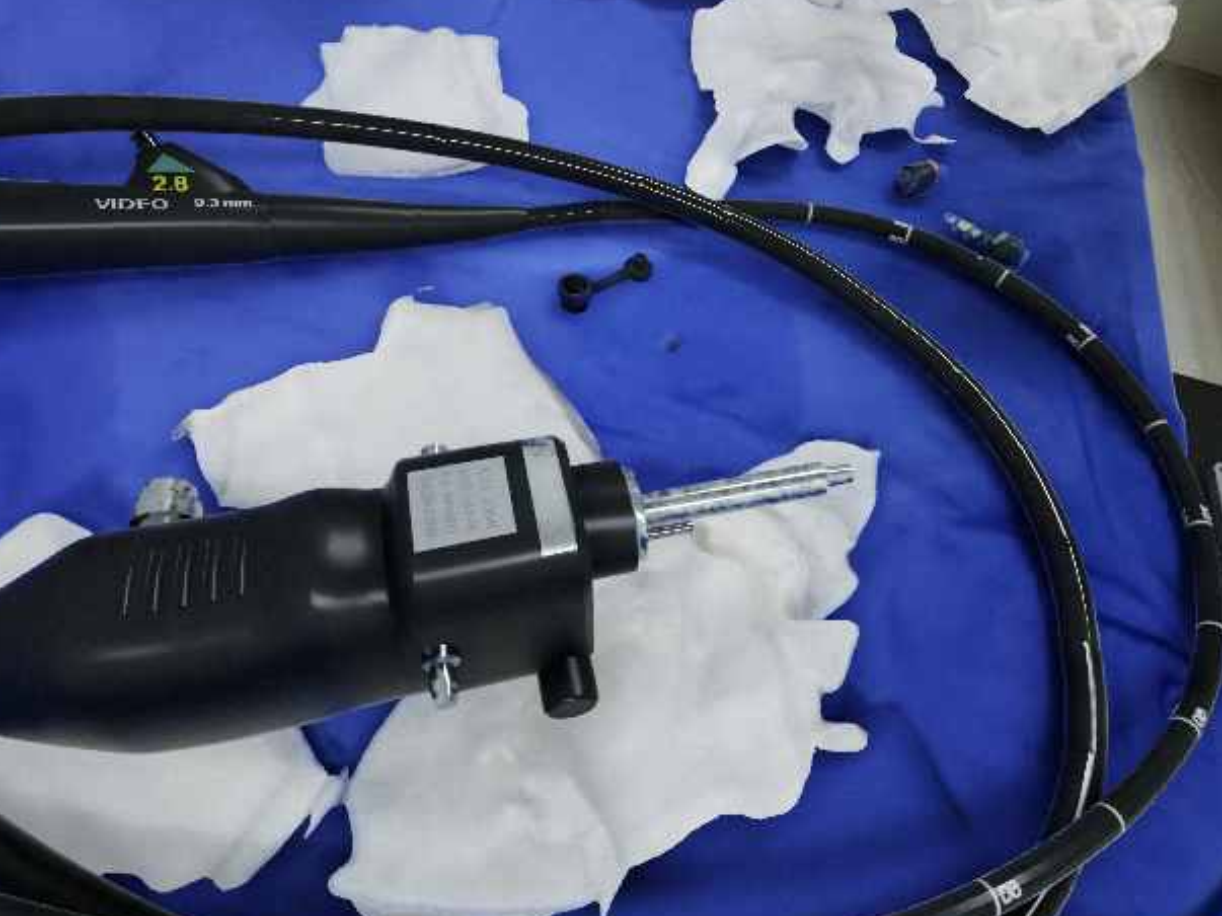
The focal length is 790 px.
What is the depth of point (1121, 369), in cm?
35.7
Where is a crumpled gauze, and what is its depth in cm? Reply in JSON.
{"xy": [864, 80], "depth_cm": 42.1}
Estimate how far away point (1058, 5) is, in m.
0.48
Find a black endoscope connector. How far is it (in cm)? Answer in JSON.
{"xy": [169, 625], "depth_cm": 17.5}
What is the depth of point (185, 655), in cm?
17.4
